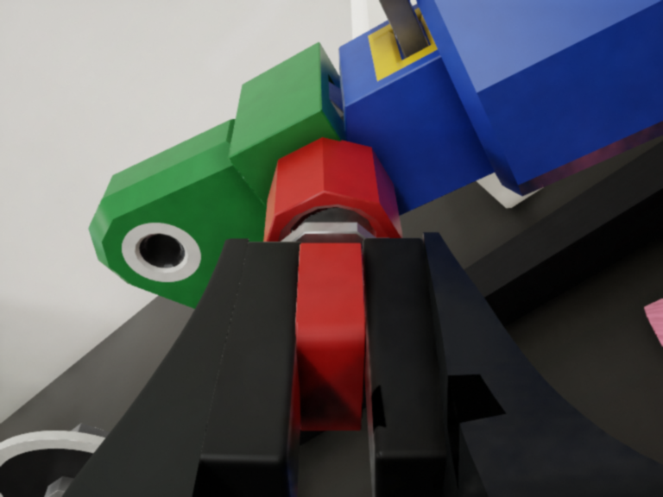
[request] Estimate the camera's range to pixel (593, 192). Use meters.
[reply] 0.271 m
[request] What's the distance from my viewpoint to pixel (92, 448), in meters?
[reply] 0.274 m
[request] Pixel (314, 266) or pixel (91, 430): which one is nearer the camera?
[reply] Pixel (314, 266)
